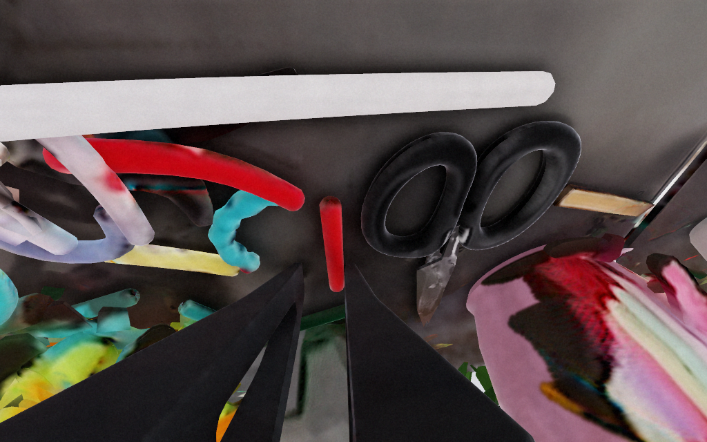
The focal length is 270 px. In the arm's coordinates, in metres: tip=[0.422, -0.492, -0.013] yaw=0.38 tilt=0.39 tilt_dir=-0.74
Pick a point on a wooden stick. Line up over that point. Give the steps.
Wooden stick: at (630, 208)
Spot straight below the gripper: (323, 267)
Error right in the image ≈ 0.124 m
Error up in the image ≈ 0.014 m
Image right, in the arm's axes = (cos(yaw), sin(yaw)) = (cos(0.38), sin(0.38)) = (0.929, 0.371)
Image up, in the arm's axes = (-sin(yaw), cos(yaw)) = (-0.371, 0.929)
Move = error right × image right + error up × image up = 0.124 × (0.929, 0.371) + 0.014 × (-0.371, 0.929) = (0.110, 0.059) m
New position = tip + move = (0.422, -0.492) + (0.110, 0.059) = (0.532, -0.433) m
Length of the move = √(0.110² + 0.059²) = 0.125 m
Lined up to begin with (within 0.02 m)? 0.125 ≥ 0.02, so no
